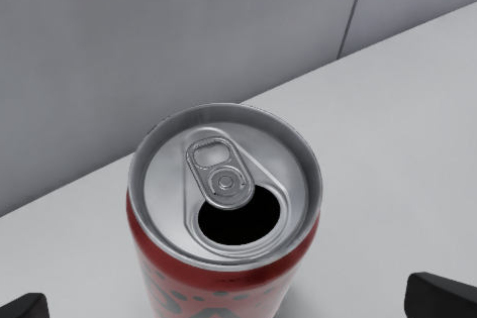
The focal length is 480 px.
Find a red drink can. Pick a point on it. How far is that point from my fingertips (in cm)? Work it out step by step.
Where the fingertips would meet: pixel (233, 309), depth ≈ 10.8 cm
Red drink can: pixel (212, 162), depth ≈ 13.8 cm
Ahead = object depth - fingertip depth = 13.8 - 10.8 = 3.0 cm
Right of the fingertips ≈ -0.4 cm
Down from the fingertips ≈ -3.5 cm
Distance = sqrt(ahead^2 + right^2 + down^2) = sqrt(3.0^2 + (-0.4)^2 + (-3.5)^2) = 4.6 cm
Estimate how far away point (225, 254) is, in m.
0.124
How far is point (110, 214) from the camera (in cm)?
29.0
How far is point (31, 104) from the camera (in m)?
0.243
